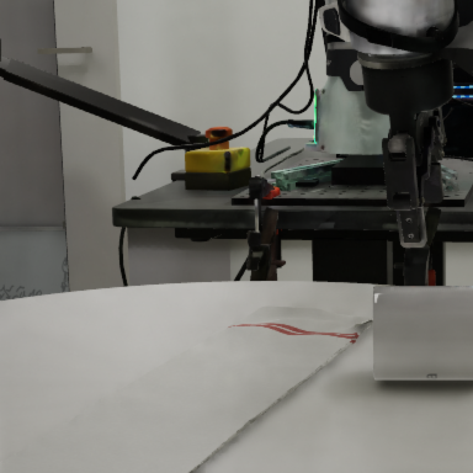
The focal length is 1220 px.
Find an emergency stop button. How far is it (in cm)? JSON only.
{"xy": [214, 160], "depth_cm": 175.2}
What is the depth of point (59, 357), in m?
1.17
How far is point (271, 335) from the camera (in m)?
1.21
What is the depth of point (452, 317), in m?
1.03
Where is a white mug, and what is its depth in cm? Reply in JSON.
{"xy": [448, 320], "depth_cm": 103.1}
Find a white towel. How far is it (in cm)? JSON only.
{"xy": [254, 368], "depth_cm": 110.6}
